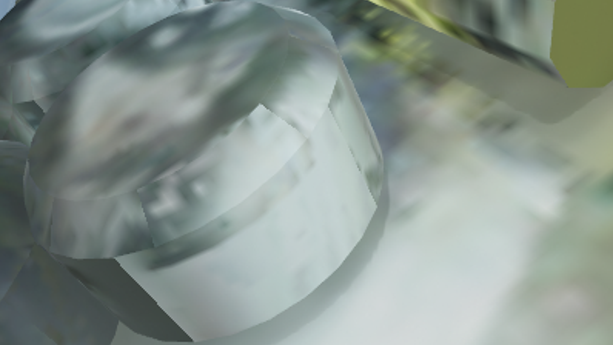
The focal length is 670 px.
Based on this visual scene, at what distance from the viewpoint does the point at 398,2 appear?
12.4 cm

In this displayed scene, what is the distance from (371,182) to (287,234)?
1.8cm

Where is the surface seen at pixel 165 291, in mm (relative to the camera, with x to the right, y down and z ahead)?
(-18, 15, 84)

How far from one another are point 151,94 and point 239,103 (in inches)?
0.67

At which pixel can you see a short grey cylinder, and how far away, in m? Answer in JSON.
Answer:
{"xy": [221, 234], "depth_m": 0.079}

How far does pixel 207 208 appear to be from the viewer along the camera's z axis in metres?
0.08

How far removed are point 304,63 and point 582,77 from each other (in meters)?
0.04

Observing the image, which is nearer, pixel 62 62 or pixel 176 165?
pixel 176 165

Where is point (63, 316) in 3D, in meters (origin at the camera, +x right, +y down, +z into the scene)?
(-0.033, 0.020, 0.091)

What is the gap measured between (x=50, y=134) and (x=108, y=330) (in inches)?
1.18

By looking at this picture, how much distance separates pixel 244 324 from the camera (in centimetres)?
9.0

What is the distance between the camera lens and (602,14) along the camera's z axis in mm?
95

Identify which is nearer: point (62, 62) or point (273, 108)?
point (273, 108)

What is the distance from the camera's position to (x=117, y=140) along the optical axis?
88 mm

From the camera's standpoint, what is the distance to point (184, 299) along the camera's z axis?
0.09 metres

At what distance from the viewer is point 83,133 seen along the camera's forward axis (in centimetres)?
9.4

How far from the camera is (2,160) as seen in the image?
10.0cm
